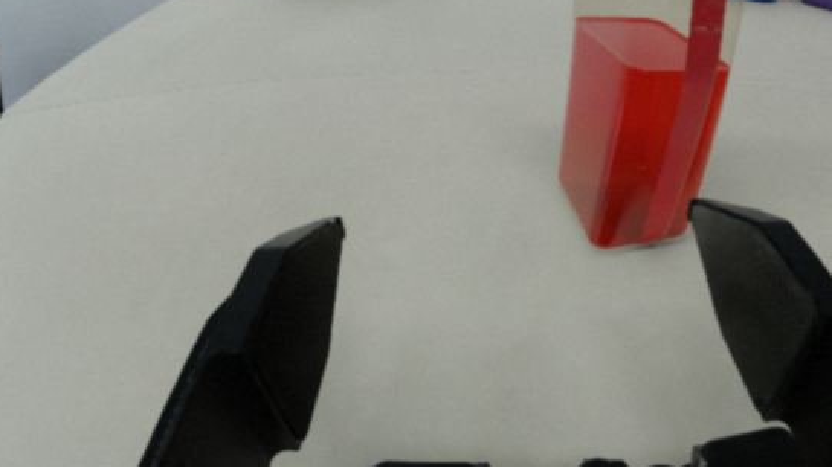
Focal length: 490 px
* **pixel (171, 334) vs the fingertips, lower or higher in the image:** lower
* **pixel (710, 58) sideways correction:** right by 5.8 centimetres
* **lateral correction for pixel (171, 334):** left
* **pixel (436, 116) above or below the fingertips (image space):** above
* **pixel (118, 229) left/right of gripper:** left
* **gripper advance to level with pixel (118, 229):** 6.3 centimetres
